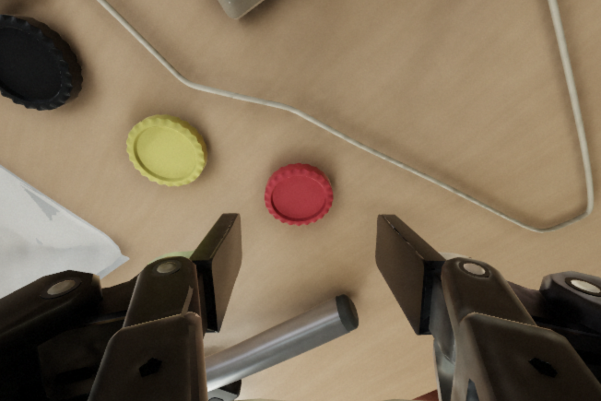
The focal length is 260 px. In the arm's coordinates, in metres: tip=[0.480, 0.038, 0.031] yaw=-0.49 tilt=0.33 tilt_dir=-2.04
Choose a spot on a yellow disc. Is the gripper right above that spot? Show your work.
Yellow disc: pixel (179, 160)
Spot straight below the gripper: (305, 204)
Offset right in the picture ≈ -0.055 m
Offset up in the picture ≈ 0.023 m
Picture right, in the arm's axes = (cos(yaw), sin(yaw)) = (cos(-0.49), sin(-0.49)) = (0.882, -0.471)
Picture up, in the arm's axes = (-sin(yaw), cos(yaw)) = (0.471, 0.882)
Move = offset right × picture right + offset up × picture up = -0.055 × (0.882, -0.471) + 0.023 × (0.471, 0.882) = (-0.038, 0.046) m
Target = tip + move = (0.480, 0.038) + (-0.038, 0.046) = (0.442, 0.084) m
Distance to move = √((-0.038)² + 0.046²) = 0.060 m
Lined up (within 0.02 m)? 0.060 ≥ 0.02, so no
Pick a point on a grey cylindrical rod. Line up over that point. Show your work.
Grey cylindrical rod: pixel (274, 347)
Spot straight below the gripper: (305, 204)
Offset right in the picture ≈ -0.017 m
Offset up in the picture ≈ -0.093 m
Picture right, in the arm's axes = (cos(yaw), sin(yaw)) = (cos(-0.49), sin(-0.49)) = (0.882, -0.471)
Picture up, in the arm's axes = (-sin(yaw), cos(yaw)) = (0.471, 0.882)
Move = offset right × picture right + offset up × picture up = -0.017 × (0.882, -0.471) + (-0.093) × (0.471, 0.882) = (-0.059, -0.074) m
Target = tip + move = (0.480, 0.038) + (-0.059, -0.074) = (0.421, -0.036) m
Distance to move = √((-0.059)² + (-0.074)²) = 0.095 m
Lined up before the move (within 0.02 m)? 0.095 ≥ 0.02, so no
